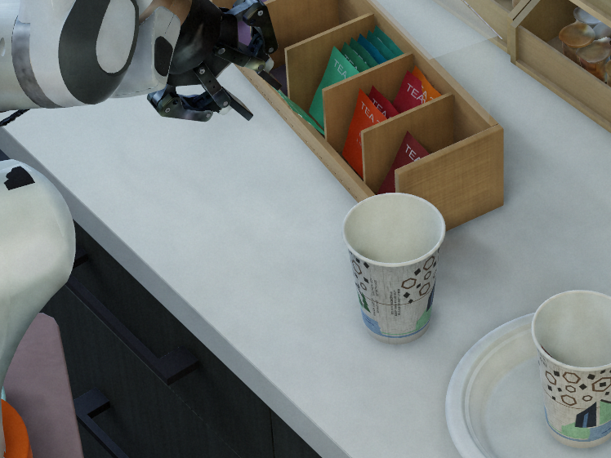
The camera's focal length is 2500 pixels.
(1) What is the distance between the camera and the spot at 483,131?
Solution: Judging by eye, the spot at 483,131 is 2.23 meters from the camera.
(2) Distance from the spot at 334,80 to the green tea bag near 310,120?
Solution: The direct distance between the green tea bag near 310,120 and the spot at 334,80 works out to 0.04 meters.
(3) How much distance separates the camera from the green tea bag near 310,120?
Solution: The green tea bag near 310,120 is at a depth of 2.36 meters.
